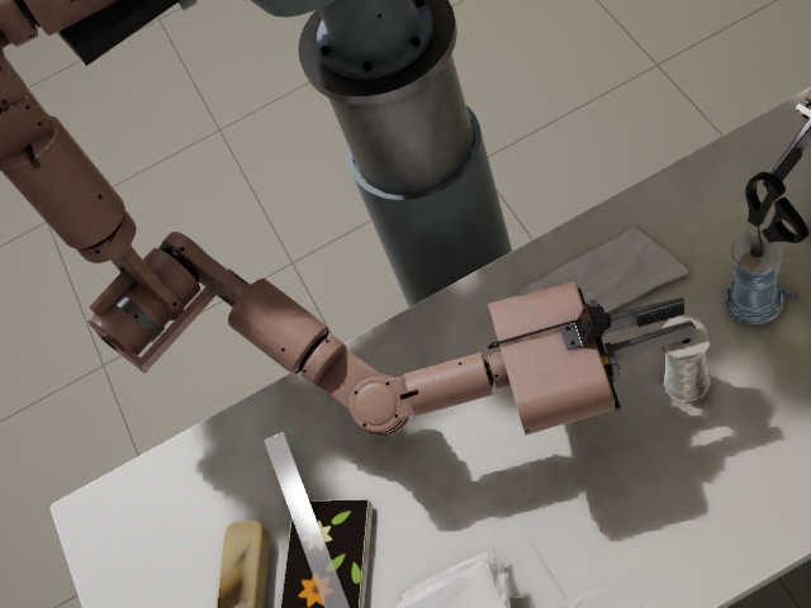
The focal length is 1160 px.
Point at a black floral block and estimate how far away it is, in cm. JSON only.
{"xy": [333, 523], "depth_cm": 130.2}
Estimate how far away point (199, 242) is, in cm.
255.2
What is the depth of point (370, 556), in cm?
129.2
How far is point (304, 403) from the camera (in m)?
1.413
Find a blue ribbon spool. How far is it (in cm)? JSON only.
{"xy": [757, 304], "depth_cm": 131.1}
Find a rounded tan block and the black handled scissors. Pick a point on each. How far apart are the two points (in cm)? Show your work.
Rounded tan block: pixel (255, 547), depth: about 129.0 cm
Black handled scissors: pixel (793, 217), depth: about 114.1 cm
Difference across the image: about 65.4 cm
Depth difference = 129.0 - 114.1 = 14.9 cm
Straight-line distance = sqrt(difference across the image^2 + depth difference^2) = sqrt(65.4^2 + 14.9^2) = 67.1 cm
